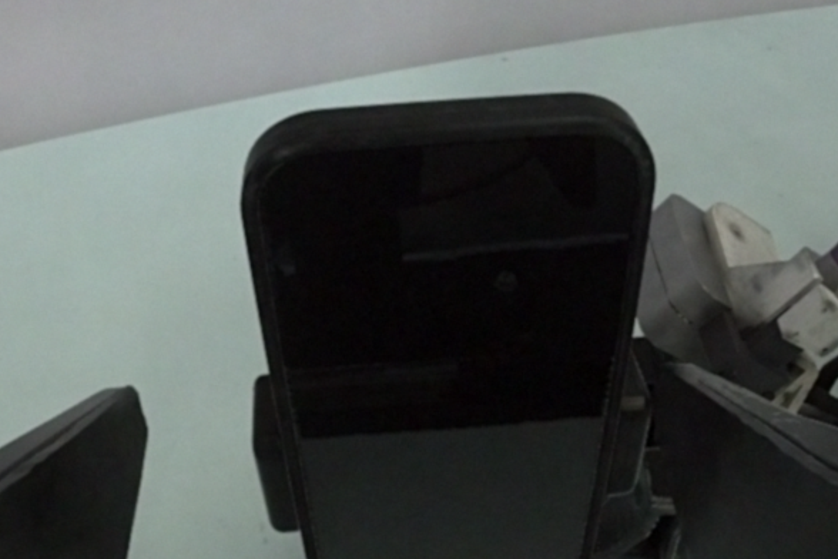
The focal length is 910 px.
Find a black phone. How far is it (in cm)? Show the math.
Pixel: (485, 372)
Edges: (267, 367), (632, 339)
Span in pixels = sqrt((632 - 267)^2 + (367 - 339)^2) = 366 px
Real span: about 7.5 cm
Depth = focal length * real span / span in pixels = 910 * 7.5 / 366 = 18.6 cm
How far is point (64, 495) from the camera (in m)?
0.113
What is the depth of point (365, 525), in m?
0.216
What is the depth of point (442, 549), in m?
0.225
